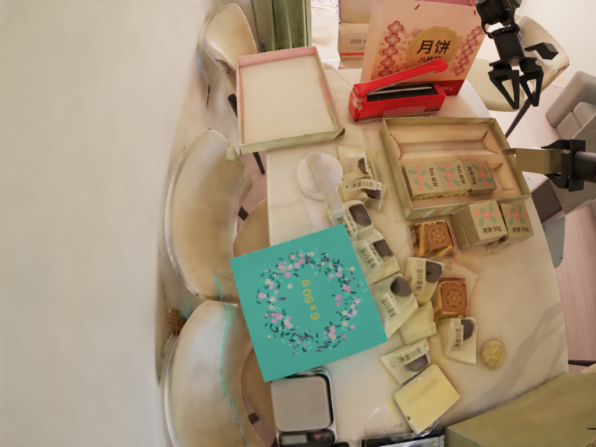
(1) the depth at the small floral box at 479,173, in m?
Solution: 0.676 metres
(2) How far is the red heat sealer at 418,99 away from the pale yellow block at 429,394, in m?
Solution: 0.767 metres
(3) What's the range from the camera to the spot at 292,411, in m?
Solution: 0.520 metres
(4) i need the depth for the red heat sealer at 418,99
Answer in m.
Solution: 0.749 metres
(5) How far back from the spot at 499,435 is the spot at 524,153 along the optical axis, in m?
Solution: 0.132 metres
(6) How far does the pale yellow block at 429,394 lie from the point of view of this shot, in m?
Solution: 0.517 metres
